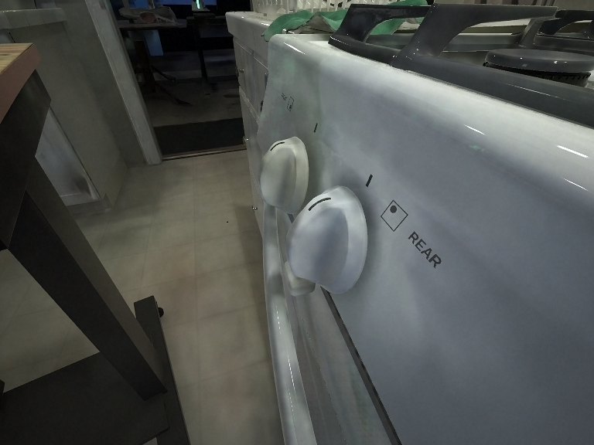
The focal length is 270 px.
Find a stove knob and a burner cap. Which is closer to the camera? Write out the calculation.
Stove knob: pixel (339, 232), depth ≈ 12.5 cm
Burner cap: pixel (520, 59), depth ≈ 18.2 cm
Comparison: 12.5 < 18.2
Answer: stove knob
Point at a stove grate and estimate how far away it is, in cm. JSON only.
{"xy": [428, 36], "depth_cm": 14.6}
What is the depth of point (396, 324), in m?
0.108
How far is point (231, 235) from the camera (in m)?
1.419
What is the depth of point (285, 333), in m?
0.186
